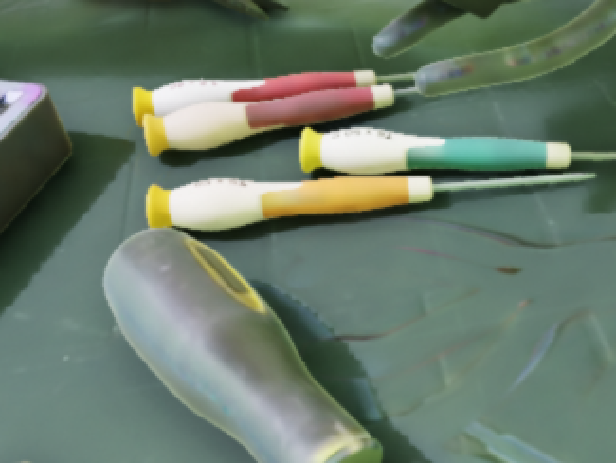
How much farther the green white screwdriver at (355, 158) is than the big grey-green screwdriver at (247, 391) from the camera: 0.07 meters.
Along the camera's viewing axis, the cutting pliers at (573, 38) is 0.19 meters out.
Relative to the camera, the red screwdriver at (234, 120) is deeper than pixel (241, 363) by 0.09 meters.
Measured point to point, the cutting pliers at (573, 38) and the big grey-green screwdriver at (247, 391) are 0.11 meters apart.
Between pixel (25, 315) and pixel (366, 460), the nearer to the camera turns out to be pixel (366, 460).
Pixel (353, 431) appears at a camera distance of 0.18 meters.
